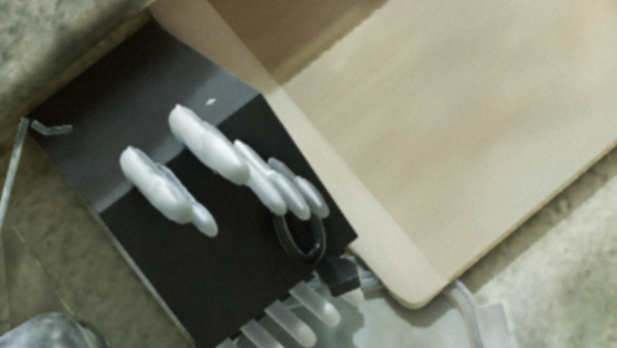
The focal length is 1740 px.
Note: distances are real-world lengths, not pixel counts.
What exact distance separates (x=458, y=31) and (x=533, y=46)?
57 mm

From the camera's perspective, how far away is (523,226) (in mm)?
1302

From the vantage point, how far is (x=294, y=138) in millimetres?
1306

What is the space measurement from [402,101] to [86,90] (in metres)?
0.237

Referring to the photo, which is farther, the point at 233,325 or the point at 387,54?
the point at 387,54

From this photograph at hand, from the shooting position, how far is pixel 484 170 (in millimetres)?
1296

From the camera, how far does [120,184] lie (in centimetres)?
111.3

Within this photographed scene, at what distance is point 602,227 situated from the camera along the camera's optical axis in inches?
51.20

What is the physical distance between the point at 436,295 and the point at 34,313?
0.296 m

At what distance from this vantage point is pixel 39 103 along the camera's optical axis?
4.378 ft

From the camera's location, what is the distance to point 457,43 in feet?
4.334

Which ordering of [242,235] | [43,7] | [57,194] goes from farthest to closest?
[57,194] > [43,7] > [242,235]

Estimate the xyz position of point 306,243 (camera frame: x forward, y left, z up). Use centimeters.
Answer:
(115.0, 0.1, -4.6)

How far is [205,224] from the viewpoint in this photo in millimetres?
1021

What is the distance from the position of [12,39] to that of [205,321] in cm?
25.5

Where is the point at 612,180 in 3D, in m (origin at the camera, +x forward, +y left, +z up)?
(1.309, -0.228, -0.005)

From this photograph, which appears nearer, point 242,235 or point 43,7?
point 242,235
